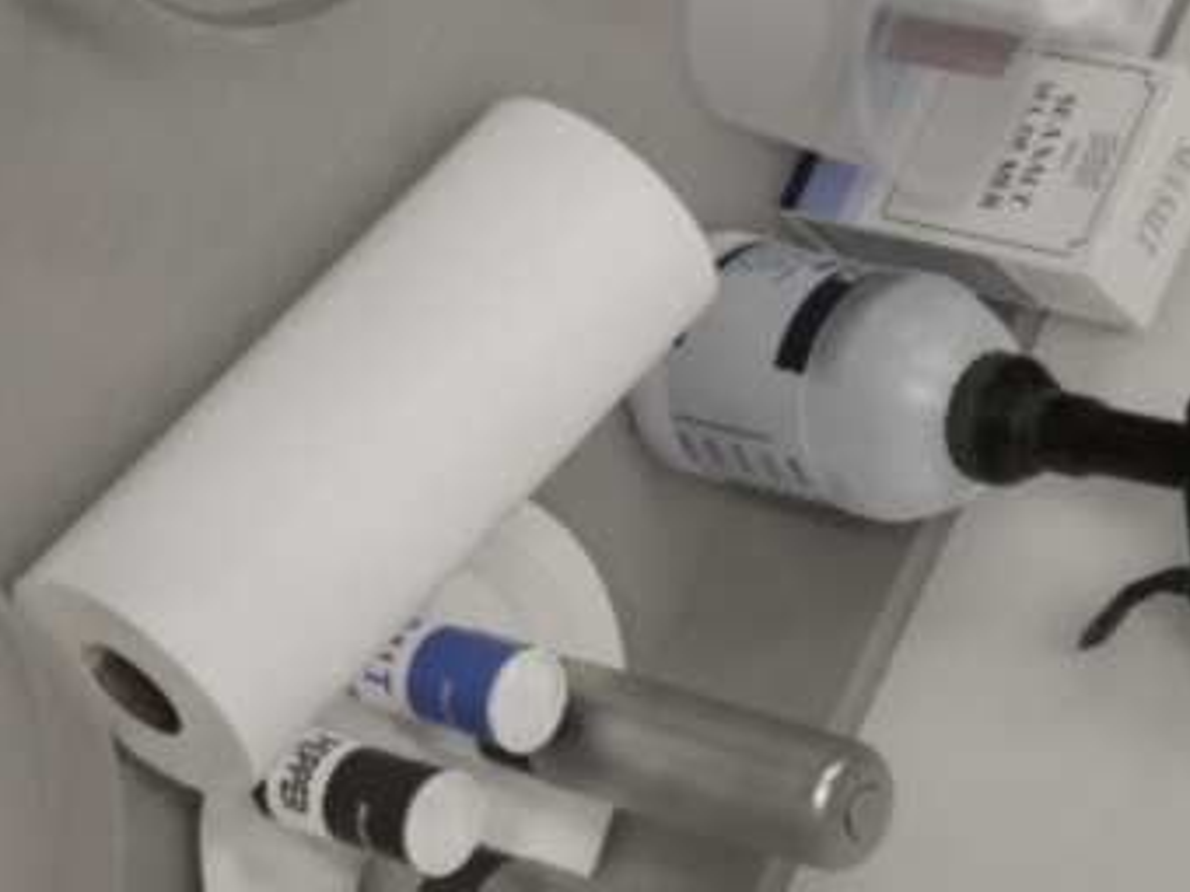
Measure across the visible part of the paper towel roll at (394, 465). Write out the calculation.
Physical size ≈ 11.4 cm
Edges: (262, 334), (477, 548)
Size in pixels = √((477 - 262)² + (548 - 334)²) = 303 px
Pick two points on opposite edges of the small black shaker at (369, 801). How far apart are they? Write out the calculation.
Physical size ≈ 3.9 cm
Edges: (353, 849), (387, 752)
Size in pixels = √((387 - 353)² + (849 - 752)²) = 103 px
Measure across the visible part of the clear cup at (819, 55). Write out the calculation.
Physical size ≈ 14.6 cm
Edges: (686, 55), (1043, 55)
Size in pixels = 1043 - 686 = 357 px
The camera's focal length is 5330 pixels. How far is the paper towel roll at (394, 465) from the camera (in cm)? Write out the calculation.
Distance = focal length · physical size / size in pixels = 5330 · 11.4 / 303 = 200.5 cm
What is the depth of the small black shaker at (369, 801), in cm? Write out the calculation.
Distance = focal length · physical size / size in pixels = 5330 · 3.9 / 103 = 201.8 cm
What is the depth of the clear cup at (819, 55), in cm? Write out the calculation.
Distance = focal length · physical size / size in pixels = 5330 · 14.6 / 357 = 218.0 cm
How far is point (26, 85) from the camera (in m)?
1.93
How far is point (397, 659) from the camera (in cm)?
205.9
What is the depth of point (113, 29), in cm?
195.5
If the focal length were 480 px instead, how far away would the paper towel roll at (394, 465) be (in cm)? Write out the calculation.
Distance = focal length · physical size / size in pixels = 480 · 11.4 / 303 = 18.1 cm
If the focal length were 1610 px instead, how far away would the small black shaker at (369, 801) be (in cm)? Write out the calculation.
Distance = focal length · physical size / size in pixels = 1610 · 3.9 / 103 = 61.0 cm
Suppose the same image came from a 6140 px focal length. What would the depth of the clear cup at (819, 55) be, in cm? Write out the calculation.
Distance = focal length · physical size / size in pixels = 6140 · 14.6 / 357 = 251.1 cm
